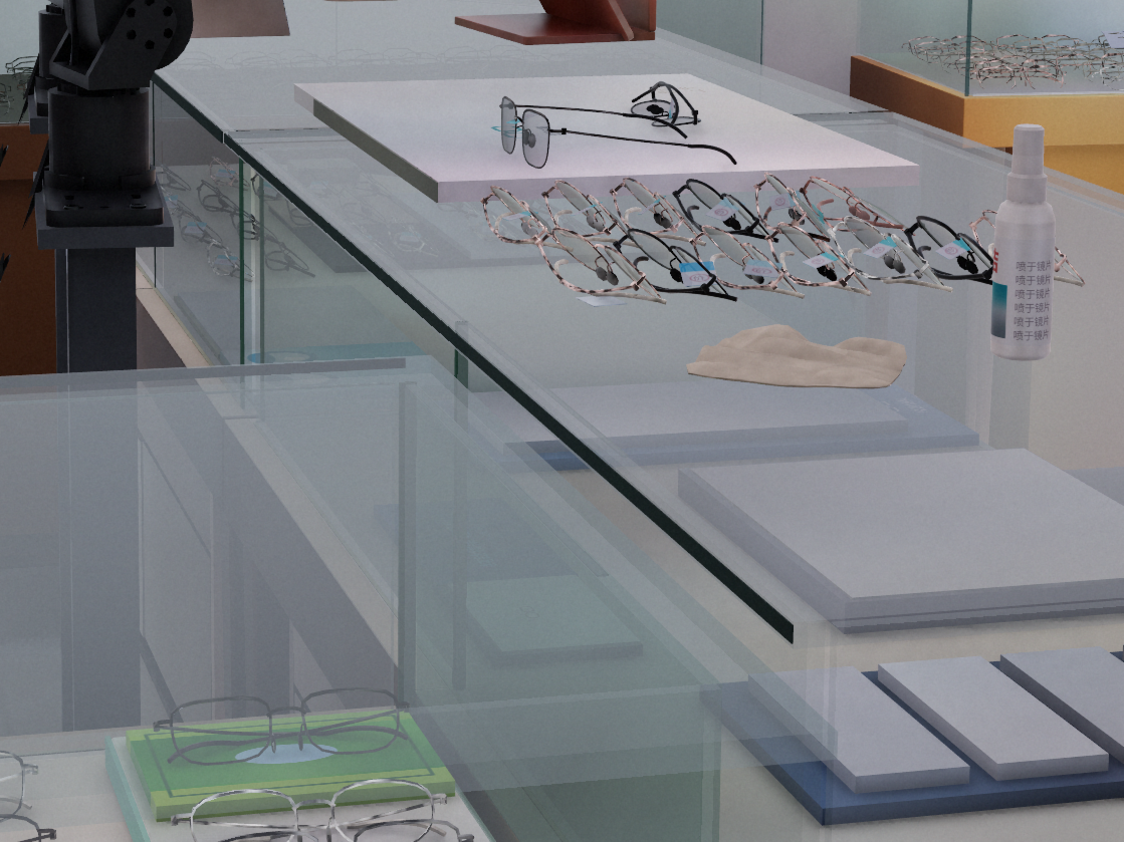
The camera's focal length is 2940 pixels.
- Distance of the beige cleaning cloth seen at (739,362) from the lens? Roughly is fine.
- approximately 5 ft
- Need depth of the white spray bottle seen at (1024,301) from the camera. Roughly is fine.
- approximately 5 ft
